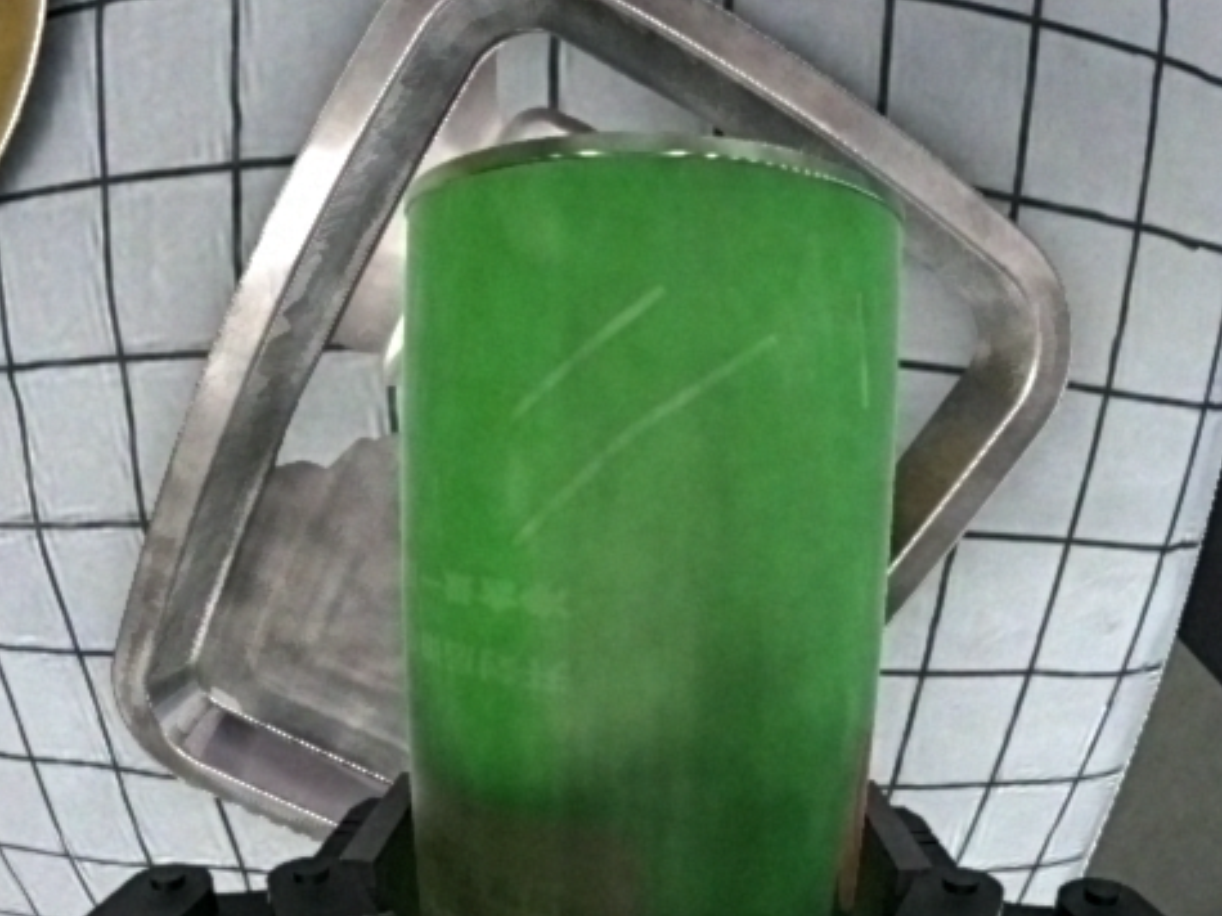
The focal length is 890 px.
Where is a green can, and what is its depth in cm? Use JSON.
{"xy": [659, 621], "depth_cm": 9.1}
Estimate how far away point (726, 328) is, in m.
0.086
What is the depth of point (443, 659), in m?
0.101
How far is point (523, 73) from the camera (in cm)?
17.4
